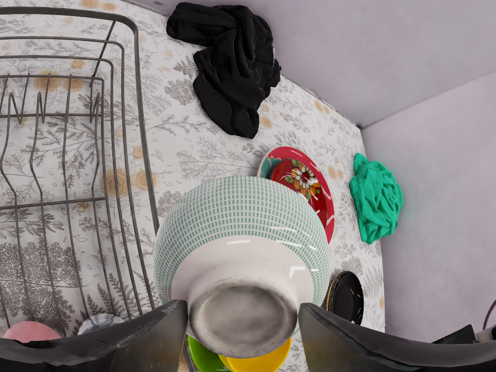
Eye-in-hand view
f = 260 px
- What is the current distance between the fingertips and the dish rack located at (148, 172), in cm?
- 14.4 centimeters
